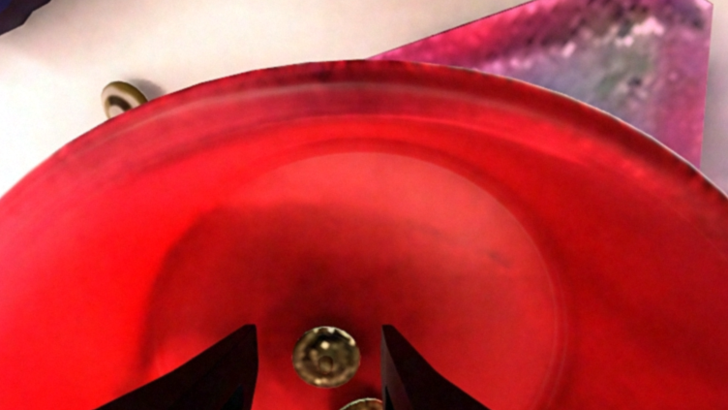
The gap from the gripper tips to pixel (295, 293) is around 15 mm.
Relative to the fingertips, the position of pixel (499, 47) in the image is higher.
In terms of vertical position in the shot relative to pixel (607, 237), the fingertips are further down.
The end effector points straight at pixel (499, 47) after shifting 44 mm to the right and 77 mm up.
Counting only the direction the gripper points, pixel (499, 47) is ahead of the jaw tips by 8 mm.
